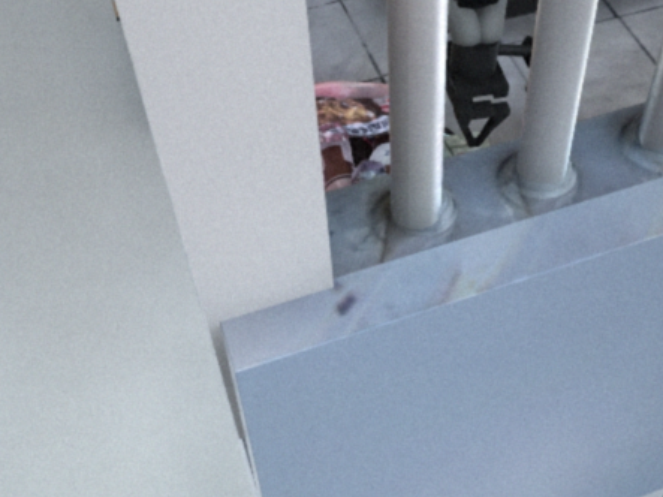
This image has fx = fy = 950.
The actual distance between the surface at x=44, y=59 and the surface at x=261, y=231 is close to 1.230 m.
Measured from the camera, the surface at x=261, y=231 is 0.847 m away.
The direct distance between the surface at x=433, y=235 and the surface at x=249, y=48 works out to 0.399 m.
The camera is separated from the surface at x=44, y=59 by 1.908 m.
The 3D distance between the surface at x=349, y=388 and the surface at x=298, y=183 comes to 0.258 m.
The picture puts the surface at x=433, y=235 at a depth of 1.031 m.
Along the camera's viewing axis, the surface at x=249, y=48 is 0.697 m out.
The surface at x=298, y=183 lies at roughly 0.817 m from the camera.
